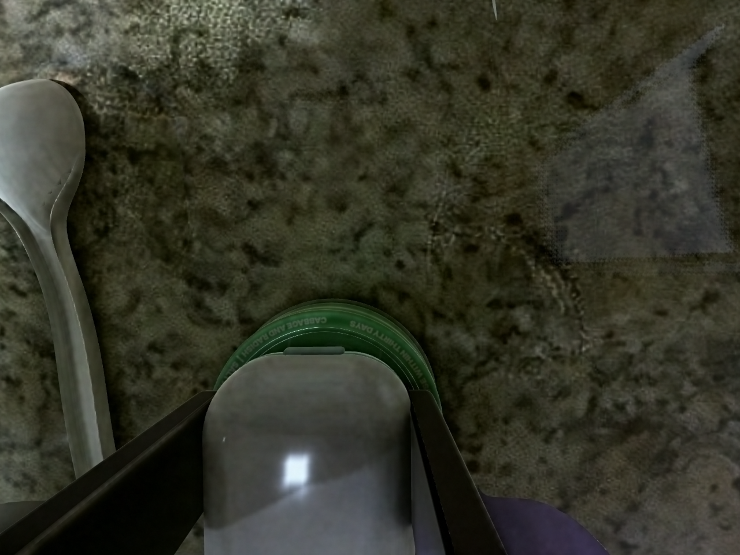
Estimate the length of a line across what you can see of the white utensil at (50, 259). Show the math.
Real size ≈ 12.3 cm
Opposite edges: (33, 79), (69, 447)
Apparent size = sqrt((69 - 33)^2 + (447 - 79)^2) = 370 px
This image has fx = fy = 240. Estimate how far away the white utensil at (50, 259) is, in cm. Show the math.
Depth = focal length * real size / apparent size = 240 * 12.3 / 370 = 8.0 cm
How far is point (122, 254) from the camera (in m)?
0.086
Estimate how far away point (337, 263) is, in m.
0.086
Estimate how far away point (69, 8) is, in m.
0.086
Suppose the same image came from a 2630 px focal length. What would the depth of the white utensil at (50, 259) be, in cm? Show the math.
Depth = focal length * real size / apparent size = 2630 * 12.3 / 370 = 87.4 cm
